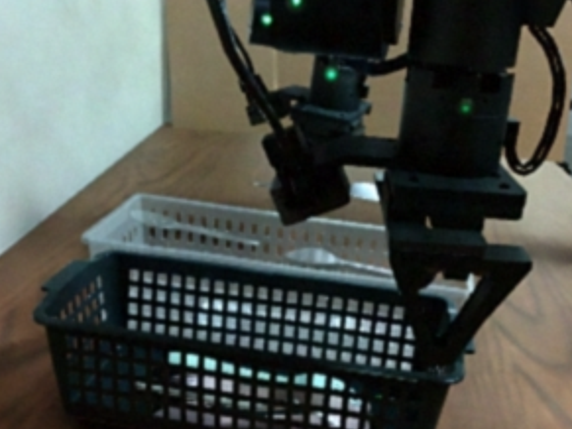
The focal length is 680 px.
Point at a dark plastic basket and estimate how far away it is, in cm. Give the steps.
Location: (120, 359)
Edges: (33, 319), (447, 389)
Apparent size = √((447 - 33)² + (389 - 319)²) = 420 px
True size ≈ 27.3 cm
Distance = focal length × true size / apparent size = 680 × 27.3 / 420 = 44.2 cm
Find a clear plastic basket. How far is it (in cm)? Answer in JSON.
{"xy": [107, 233], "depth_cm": 62.4}
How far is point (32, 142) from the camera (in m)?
0.808
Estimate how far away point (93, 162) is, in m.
1.024
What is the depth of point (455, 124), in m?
0.344
